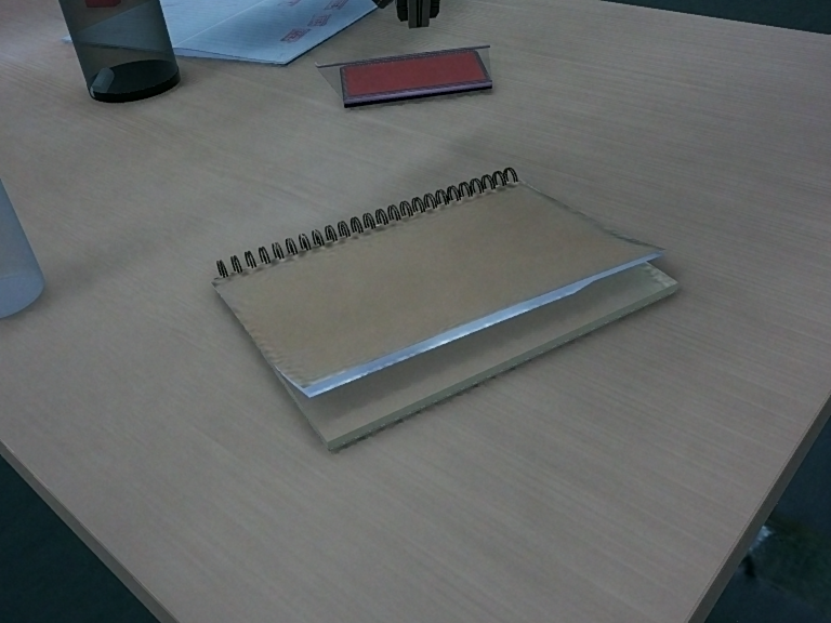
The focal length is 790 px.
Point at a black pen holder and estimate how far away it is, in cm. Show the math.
Location: (119, 61)
Edges: (77, 56), (167, 31)
Size in pixels = sqrt((167 - 77)^2 + (56 - 31)^2) = 93 px
Physical size ≈ 8.0 cm
Depth = focal length * physical size / size in pixels = 790 * 8.0 / 93 = 68.0 cm
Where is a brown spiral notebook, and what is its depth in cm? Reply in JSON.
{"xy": [384, 358], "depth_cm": 36.3}
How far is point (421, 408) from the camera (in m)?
0.361
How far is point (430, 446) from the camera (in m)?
0.343
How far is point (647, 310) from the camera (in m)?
0.406
